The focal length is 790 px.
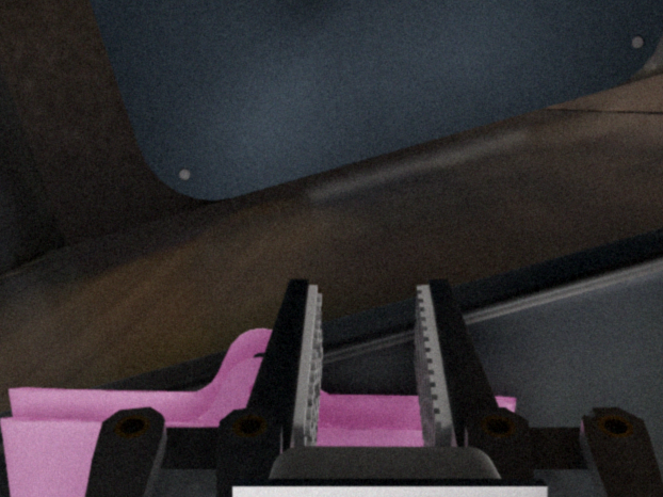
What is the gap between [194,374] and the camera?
0.22 meters

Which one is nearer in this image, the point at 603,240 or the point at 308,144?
the point at 603,240

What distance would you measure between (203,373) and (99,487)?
0.09m

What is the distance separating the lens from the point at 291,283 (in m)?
0.19

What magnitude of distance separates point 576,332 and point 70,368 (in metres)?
0.21

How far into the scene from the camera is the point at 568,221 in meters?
0.32

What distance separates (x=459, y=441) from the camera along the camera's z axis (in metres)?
0.14

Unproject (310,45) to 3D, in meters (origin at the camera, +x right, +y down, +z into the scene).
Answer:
(-0.020, -0.195, 0.763)

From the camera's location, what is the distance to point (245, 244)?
53.7 cm

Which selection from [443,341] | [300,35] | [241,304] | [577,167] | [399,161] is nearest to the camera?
[443,341]

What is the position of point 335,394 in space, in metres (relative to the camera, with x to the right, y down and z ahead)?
(0.001, 0.038, 0.207)

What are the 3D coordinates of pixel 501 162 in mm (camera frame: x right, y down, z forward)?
(123, -62, 568)

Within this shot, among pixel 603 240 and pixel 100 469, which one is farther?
pixel 603 240

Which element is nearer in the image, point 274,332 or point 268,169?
point 274,332

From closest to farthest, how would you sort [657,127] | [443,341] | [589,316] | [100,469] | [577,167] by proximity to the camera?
[100,469] < [443,341] < [589,316] < [577,167] < [657,127]

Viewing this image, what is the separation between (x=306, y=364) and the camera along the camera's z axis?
163 millimetres

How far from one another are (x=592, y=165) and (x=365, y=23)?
379mm

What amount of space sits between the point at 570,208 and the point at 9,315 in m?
0.38

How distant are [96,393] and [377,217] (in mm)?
299

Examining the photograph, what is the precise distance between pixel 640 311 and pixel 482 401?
7.3 centimetres

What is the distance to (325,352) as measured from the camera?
0.21 metres

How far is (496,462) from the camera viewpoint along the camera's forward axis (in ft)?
0.42

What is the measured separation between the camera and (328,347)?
20.7cm
